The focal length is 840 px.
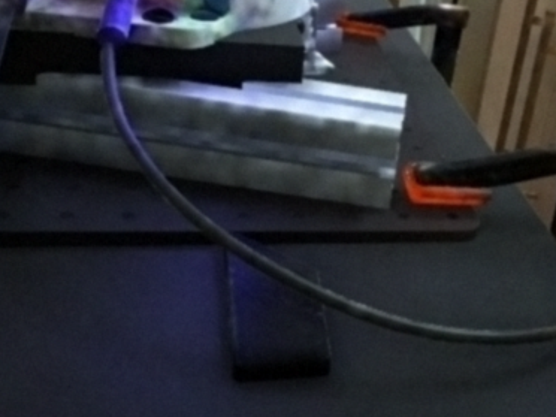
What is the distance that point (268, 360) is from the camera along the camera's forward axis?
0.311 metres

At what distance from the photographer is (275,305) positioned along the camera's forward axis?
0.338 m

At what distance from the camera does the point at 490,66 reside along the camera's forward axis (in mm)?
1149

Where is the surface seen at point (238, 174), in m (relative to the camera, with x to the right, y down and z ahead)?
(-0.018, -0.017, 0.417)

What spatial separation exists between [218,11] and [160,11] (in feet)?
0.089

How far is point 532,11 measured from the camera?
77.0cm

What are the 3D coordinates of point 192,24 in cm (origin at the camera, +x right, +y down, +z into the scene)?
(-3.9, -8.6, 40.4)

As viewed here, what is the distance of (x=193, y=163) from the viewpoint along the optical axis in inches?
16.51

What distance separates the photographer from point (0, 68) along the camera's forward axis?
0.410m

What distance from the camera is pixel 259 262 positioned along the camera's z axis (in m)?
0.309

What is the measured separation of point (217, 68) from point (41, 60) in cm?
7.9

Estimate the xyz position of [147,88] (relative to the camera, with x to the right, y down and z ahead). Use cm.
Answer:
(-5.9, -5.6, 40.6)

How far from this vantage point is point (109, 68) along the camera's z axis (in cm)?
37.2

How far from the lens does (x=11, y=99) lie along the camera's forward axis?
422 mm

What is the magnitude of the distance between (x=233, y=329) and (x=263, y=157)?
0.112m
